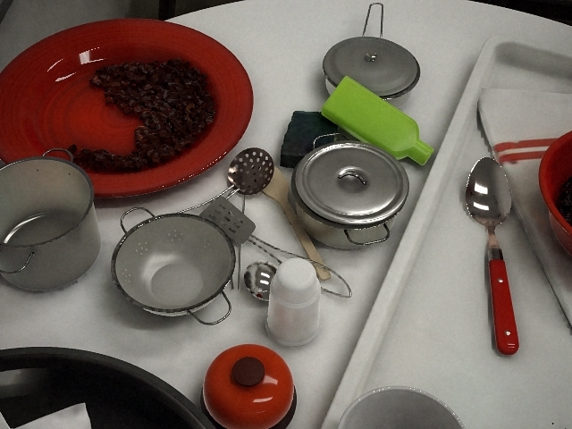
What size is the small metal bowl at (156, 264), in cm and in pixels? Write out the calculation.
True span: about 9.8 cm
Edges: (113, 250), (231, 277)
Apparent span = sqrt((231 - 113)^2 + (277 - 250)^2) = 121 px
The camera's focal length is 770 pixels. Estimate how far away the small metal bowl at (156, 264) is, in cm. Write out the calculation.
Distance from the camera = focal length * true span / apparent span = 770 * 9.8 / 121 = 62.4 cm
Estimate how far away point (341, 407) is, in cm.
53.9
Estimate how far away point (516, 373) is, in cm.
58.9
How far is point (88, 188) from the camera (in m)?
0.627
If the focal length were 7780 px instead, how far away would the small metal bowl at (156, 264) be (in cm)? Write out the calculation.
Distance from the camera = focal length * true span / apparent span = 7780 * 9.8 / 121 = 630.1 cm
